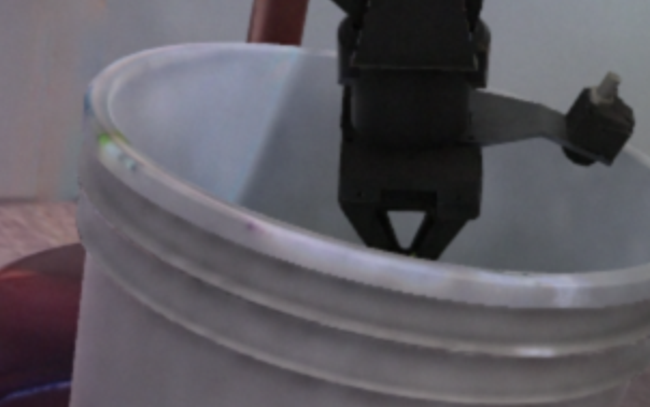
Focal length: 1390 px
**Which one is deeper in the image, the spot at pixel (1, 373) or the spot at pixel (356, 343)? Use a full sentence.**
Given the spot at pixel (356, 343) and the spot at pixel (1, 373), the farther one from the lens is the spot at pixel (1, 373).

**Which lies at the greater depth: the spot at pixel (509, 209) or the spot at pixel (614, 149)? Use a full sentence.**
Ranking the spot at pixel (509, 209) and the spot at pixel (614, 149) by depth, the farther comes out as the spot at pixel (509, 209).

**Give me the depth of the spot at pixel (552, 149). Use a full sentence.**
The distance from the camera to the spot at pixel (552, 149) comes out to 80.1 cm.

**If you measured straight from the spot at pixel (509, 209) to the spot at pixel (552, 149) with a ruler, what would you get? Use a full sentence.**
In the real scene, the spot at pixel (509, 209) and the spot at pixel (552, 149) are separated by 4.6 cm, point to point.

**how far away is the spot at pixel (543, 141) from the camera in this shot
Use a full sentence.**
The spot at pixel (543, 141) lies at roughly 80.4 cm from the camera.

**please estimate depth for the spot at pixel (102, 80)
Use a full sentence.**
The distance from the camera to the spot at pixel (102, 80) is 68.7 cm.

